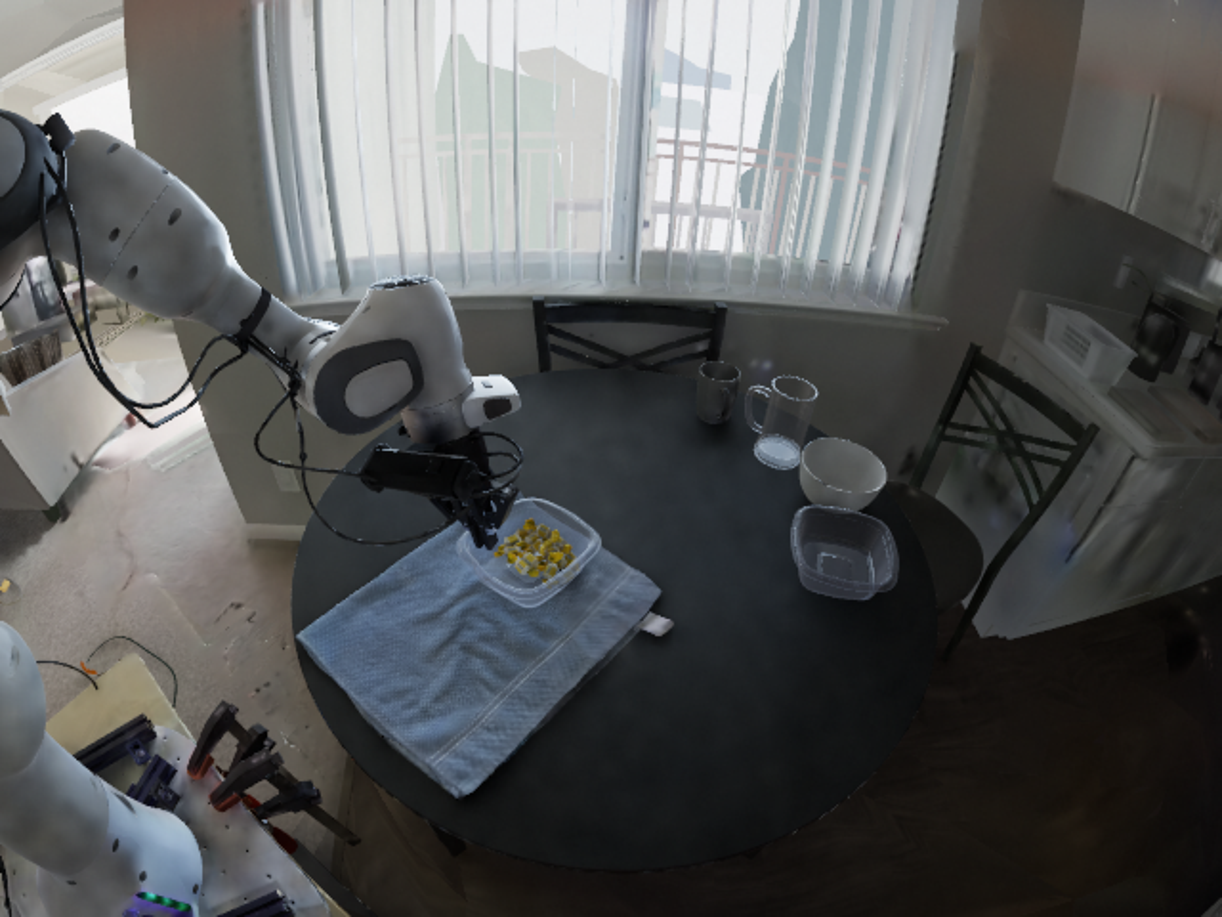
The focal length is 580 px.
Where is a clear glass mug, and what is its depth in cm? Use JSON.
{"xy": [785, 402], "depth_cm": 98.9}
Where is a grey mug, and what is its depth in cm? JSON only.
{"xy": [716, 394], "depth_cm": 112.8}
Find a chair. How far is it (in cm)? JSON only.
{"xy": [934, 520], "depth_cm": 139.5}
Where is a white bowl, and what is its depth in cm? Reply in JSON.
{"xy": [841, 472], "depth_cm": 103.1}
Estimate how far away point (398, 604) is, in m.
0.756
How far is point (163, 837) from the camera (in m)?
0.342
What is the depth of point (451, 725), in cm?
61.6
